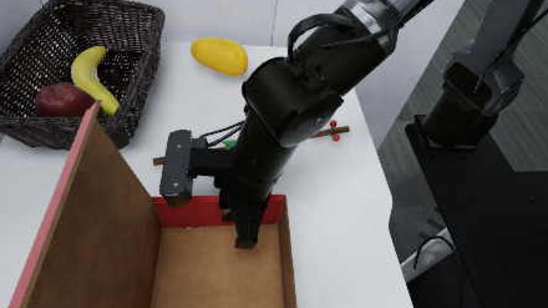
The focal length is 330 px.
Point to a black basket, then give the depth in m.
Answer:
(45, 136), 0.461 m

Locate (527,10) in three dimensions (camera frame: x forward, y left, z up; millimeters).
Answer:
(324, -272, 153)

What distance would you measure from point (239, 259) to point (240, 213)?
0.367 feet

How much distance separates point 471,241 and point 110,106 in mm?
590

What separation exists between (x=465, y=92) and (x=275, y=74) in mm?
354

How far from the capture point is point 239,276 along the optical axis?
0.437 m

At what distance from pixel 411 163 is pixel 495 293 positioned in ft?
3.780

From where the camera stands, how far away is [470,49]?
43.2 centimetres

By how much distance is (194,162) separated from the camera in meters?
0.335

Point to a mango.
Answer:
[212,56]

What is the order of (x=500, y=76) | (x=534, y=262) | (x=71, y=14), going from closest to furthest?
(x=500, y=76), (x=534, y=262), (x=71, y=14)

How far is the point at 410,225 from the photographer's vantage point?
134.2 cm

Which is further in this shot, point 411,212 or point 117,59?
point 411,212

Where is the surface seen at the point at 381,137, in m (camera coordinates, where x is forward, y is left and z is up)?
(1.075, -0.362, 0.055)

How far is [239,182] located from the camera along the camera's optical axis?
13.61 inches

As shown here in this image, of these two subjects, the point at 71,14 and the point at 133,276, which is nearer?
the point at 133,276

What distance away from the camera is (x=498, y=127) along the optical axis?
1742 mm

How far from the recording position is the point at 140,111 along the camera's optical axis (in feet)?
1.791

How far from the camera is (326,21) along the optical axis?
0.213m
